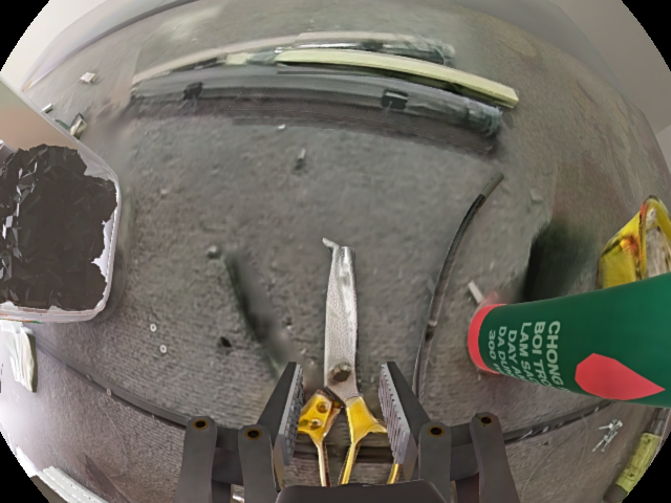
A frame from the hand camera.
Between the curved grey strip at (423, 362) and the long grey strip at (350, 105), the one that comes first in depth is the curved grey strip.
The distance between the lens and the yellow handled scissors at (343, 332) is 16.2 centimetres.
Measured point to point, the long narrow strip at (395, 44) and the long grey strip at (350, 105) are 11.5 centimetres apart.
Out of the spot at (354, 452) and the pale yellow strip at (367, 60), the one further from the camera is the pale yellow strip at (367, 60).
Comparing how far the spot at (510, 328) and the long narrow strip at (395, 44) are from the camera, the farther is the long narrow strip at (395, 44).
From the lens, the spot at (330, 65) is about 20.9 centimetres away.
The curved grey strip at (423, 362) and the pale yellow strip at (367, 60) sit about 26.1 centimetres from each other.
